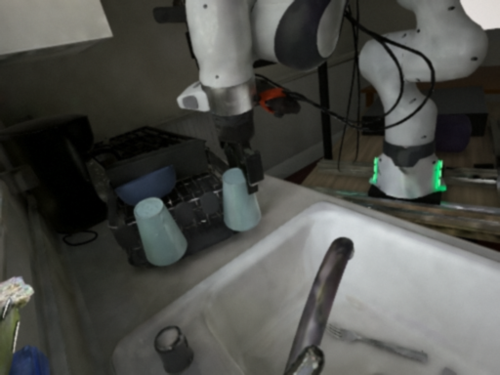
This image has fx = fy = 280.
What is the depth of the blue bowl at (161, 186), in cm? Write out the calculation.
Real size ≈ 15.0 cm
Edge pixels: (121, 199), (175, 177)
Size in pixels = √((175 - 121)² + (199 - 177)²) = 58 px
Distance from the camera = focal length × real size / size in pixels = 280 × 15.0 / 58 = 72.4 cm
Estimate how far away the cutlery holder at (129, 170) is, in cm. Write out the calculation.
Real size ≈ 29.8 cm
Edge pixels: (110, 182), (206, 153)
Size in pixels = √((206 - 110)² + (182 - 153)²) = 100 px
Distance from the camera = focal length × real size / size in pixels = 280 × 29.8 / 100 = 83.4 cm
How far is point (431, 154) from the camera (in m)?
0.686
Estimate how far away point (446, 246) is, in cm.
50.4
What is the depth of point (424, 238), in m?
0.530
